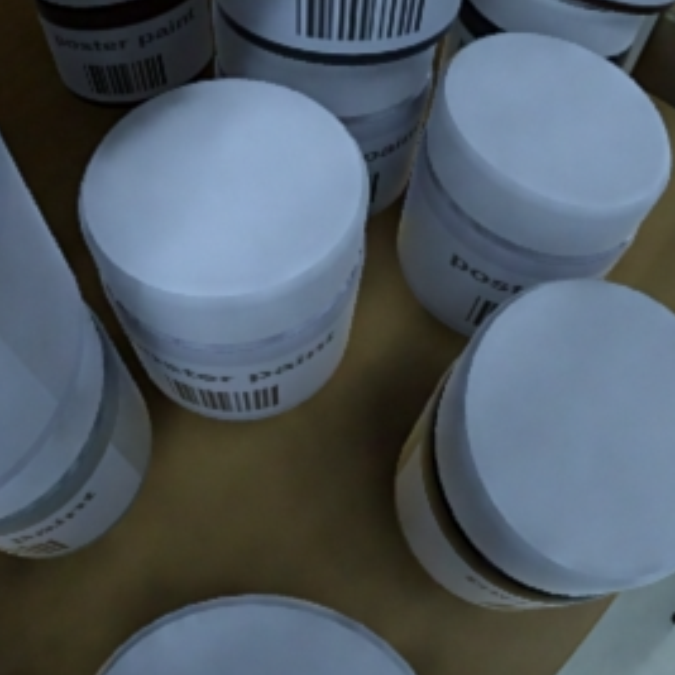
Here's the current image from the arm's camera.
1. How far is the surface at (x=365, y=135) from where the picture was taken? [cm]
~12.9 cm
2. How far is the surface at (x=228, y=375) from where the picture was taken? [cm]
~11.1 cm
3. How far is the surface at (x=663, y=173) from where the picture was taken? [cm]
~10.7 cm
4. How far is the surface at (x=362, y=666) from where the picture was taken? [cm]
~7.1 cm
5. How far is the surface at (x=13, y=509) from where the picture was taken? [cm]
~8.7 cm
